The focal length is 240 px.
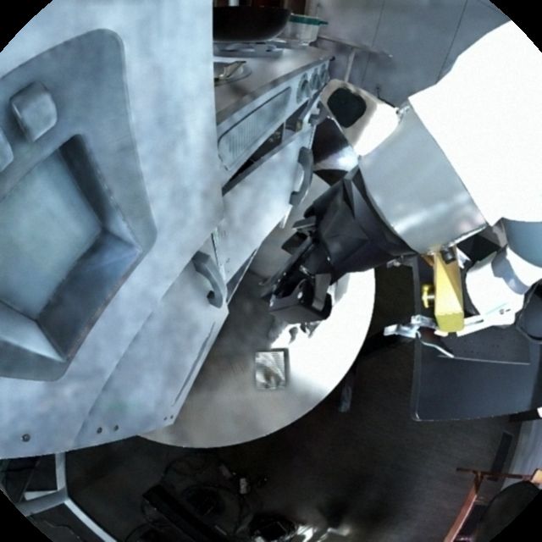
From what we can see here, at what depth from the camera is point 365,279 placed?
24.23 inches

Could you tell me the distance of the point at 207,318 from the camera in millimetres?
352

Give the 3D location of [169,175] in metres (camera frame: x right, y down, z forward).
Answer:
(-0.058, -0.054, 0.121)

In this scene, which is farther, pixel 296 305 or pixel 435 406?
pixel 435 406

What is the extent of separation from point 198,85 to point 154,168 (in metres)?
0.05

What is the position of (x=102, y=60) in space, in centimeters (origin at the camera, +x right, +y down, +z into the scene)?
(-6.0, -7.5, 4.6)

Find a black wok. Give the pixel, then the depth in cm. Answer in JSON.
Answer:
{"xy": [259, 24], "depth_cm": 21.0}

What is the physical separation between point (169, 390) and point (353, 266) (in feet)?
0.98

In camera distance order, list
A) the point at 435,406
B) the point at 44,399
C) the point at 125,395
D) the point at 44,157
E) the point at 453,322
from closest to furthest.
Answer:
the point at 44,157 < the point at 44,399 < the point at 453,322 < the point at 125,395 < the point at 435,406

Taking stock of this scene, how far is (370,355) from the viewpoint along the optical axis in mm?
924

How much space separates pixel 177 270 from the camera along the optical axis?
17.9cm

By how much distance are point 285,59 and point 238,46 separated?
0.14 m

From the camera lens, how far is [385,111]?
96 mm

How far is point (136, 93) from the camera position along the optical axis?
7.0cm

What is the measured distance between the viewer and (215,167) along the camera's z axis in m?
0.16

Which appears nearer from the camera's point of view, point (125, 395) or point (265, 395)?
point (125, 395)

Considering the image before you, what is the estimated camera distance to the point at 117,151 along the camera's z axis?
79 mm

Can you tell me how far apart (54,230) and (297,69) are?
0.34 meters
